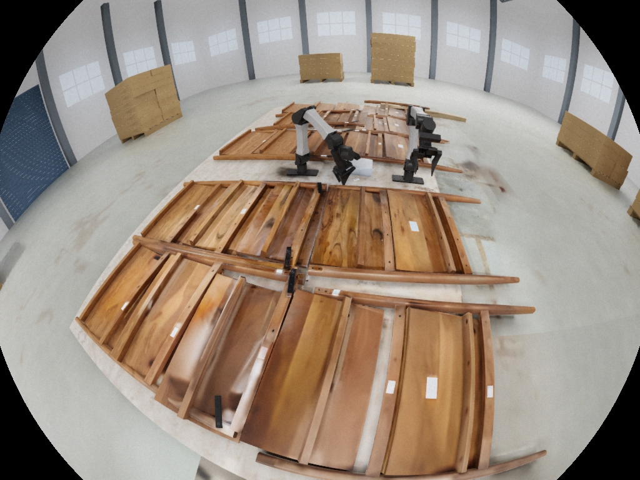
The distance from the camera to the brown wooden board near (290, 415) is 0.485 metres.
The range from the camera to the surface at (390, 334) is 0.677 metres.
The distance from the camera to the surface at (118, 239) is 1.145 metres.
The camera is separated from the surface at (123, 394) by 0.493 metres.
